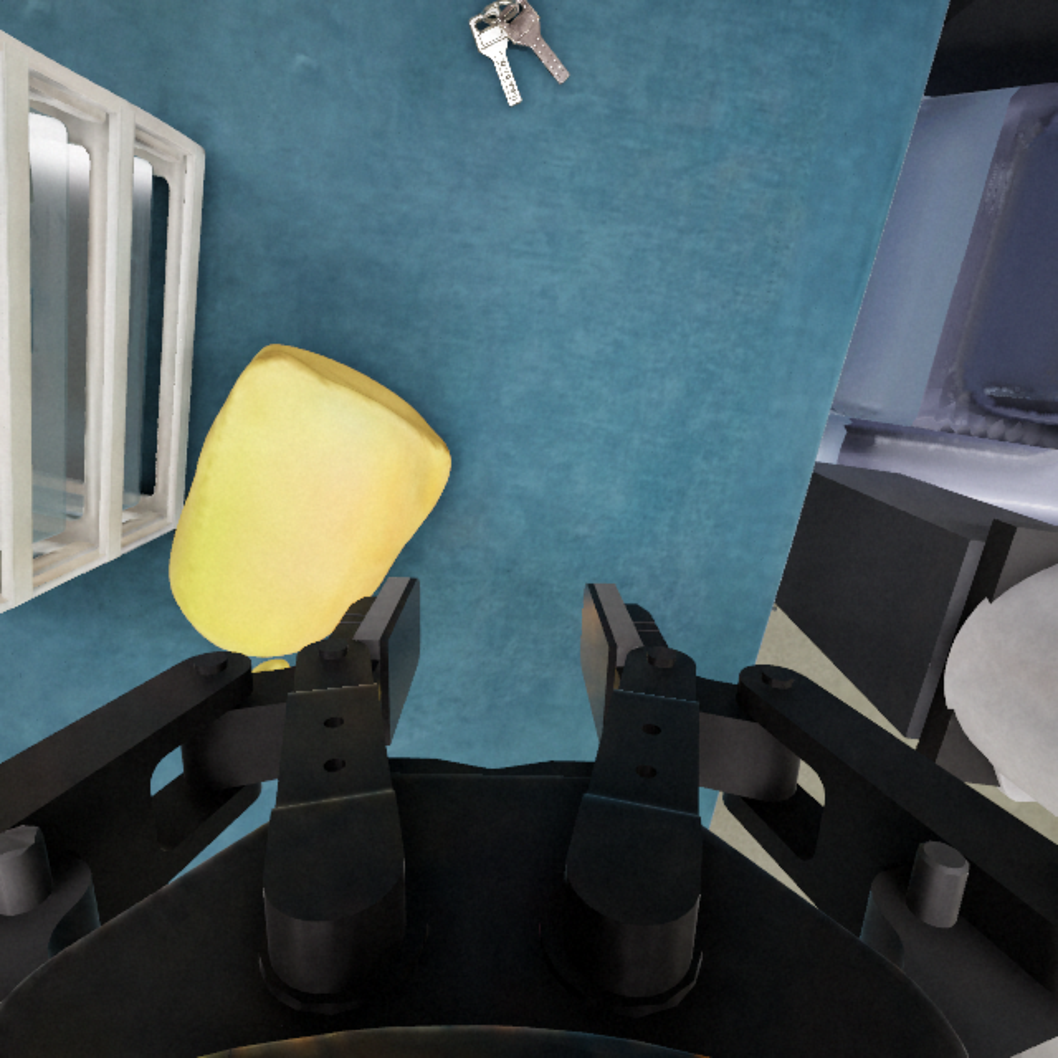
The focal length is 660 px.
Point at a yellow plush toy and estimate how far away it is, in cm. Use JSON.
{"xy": [313, 498], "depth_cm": 30.6}
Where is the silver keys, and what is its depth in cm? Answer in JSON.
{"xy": [495, 45], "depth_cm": 33.2}
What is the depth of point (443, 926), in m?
0.062
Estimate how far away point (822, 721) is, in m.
0.098
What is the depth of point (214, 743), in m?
0.104
